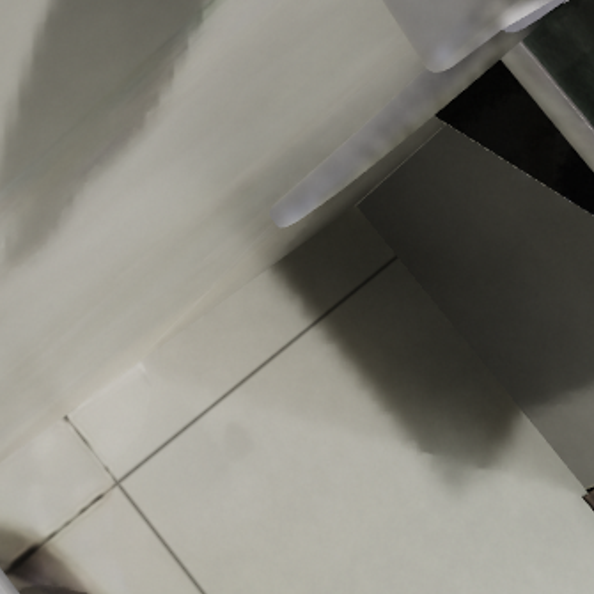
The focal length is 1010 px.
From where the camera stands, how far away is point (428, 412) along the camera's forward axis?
145.9 cm

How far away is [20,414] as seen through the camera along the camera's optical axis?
0.838m

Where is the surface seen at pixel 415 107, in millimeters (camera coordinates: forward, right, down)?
(166, 19, -31)

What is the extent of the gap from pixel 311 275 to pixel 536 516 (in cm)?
47.6

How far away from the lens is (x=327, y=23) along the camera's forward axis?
390mm

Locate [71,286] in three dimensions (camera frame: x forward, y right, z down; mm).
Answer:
(498, -111, -5)

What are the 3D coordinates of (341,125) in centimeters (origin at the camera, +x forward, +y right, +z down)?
(66.7, 2.9, -11.4)

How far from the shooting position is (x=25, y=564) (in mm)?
1100

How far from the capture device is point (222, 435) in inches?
50.45

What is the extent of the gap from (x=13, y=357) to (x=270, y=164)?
185 mm

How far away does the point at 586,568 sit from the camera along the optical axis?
1484mm

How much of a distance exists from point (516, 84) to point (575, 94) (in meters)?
0.110

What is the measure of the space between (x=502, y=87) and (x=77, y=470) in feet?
2.211

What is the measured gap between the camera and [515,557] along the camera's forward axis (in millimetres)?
1429

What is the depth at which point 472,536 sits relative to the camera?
4.619 feet

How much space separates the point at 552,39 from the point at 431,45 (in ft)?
1.897

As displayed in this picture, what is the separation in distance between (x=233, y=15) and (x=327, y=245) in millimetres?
1199

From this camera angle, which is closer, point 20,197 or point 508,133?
point 20,197

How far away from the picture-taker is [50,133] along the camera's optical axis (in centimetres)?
27.7
